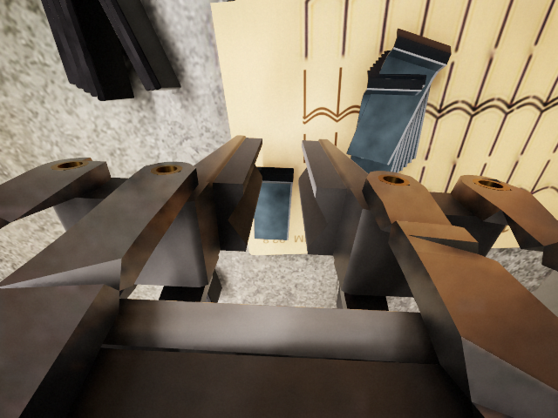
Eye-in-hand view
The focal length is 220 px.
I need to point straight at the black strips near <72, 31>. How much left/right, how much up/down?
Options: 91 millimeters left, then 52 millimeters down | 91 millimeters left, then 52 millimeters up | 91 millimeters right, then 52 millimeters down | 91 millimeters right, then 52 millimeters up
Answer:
91 millimeters left, then 52 millimeters up
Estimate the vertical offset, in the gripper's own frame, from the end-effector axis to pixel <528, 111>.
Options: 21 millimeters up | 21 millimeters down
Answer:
21 millimeters up
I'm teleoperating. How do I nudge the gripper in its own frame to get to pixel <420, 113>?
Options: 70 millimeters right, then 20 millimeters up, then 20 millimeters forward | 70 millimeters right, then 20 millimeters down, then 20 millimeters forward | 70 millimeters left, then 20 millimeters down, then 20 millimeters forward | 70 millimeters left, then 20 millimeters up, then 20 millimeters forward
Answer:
70 millimeters right, then 20 millimeters up, then 20 millimeters forward
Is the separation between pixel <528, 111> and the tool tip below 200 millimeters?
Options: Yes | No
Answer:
Yes
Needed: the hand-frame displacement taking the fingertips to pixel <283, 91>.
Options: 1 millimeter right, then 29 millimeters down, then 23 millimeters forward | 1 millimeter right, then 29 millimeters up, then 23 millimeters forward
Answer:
1 millimeter right, then 29 millimeters up, then 23 millimeters forward
